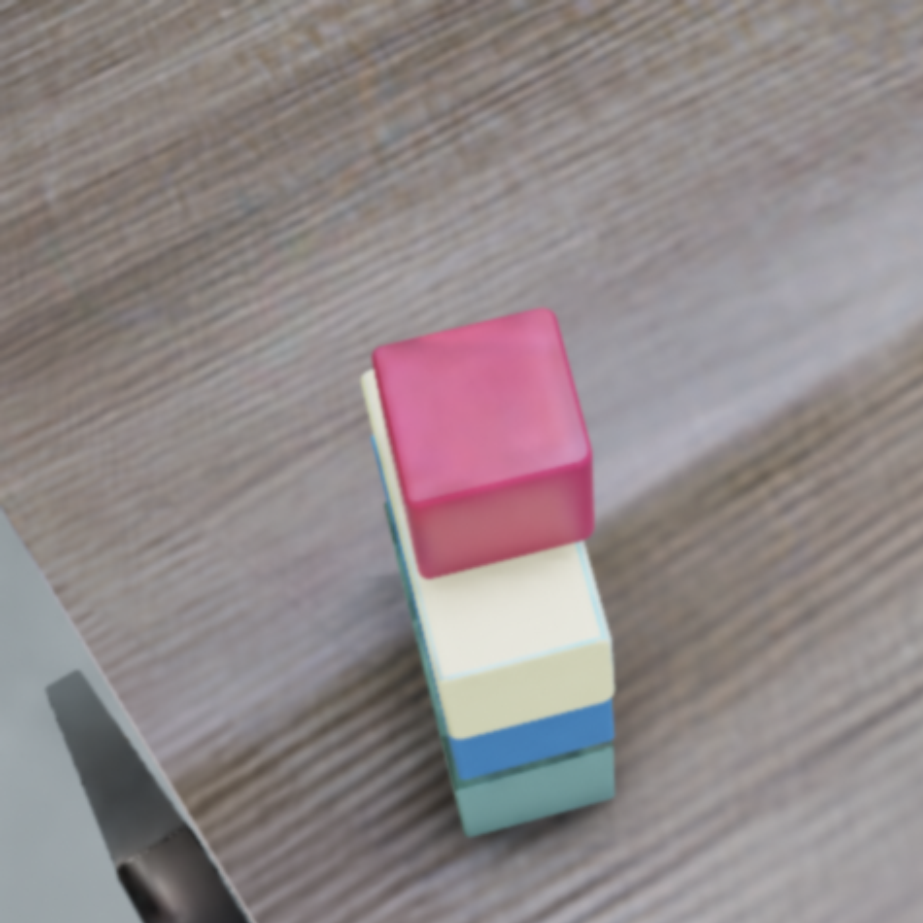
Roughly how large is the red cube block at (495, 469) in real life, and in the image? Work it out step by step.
Actual size ≈ 4.0 cm
Endpoints: (461, 326), (516, 557)
Apparent size = √((516 - 461)² + (557 - 326)²) = 237 px
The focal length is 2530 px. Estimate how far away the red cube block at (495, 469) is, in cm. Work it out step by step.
Distance = focal length · actual size / apparent size = 2530 · 4.0 / 237 = 42.7 cm
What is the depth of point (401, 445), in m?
0.393
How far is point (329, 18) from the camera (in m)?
0.568
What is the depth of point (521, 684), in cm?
42.0
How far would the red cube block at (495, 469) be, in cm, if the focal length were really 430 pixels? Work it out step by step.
Distance = focal length · actual size / apparent size = 430 · 4.0 / 237 = 7.3 cm
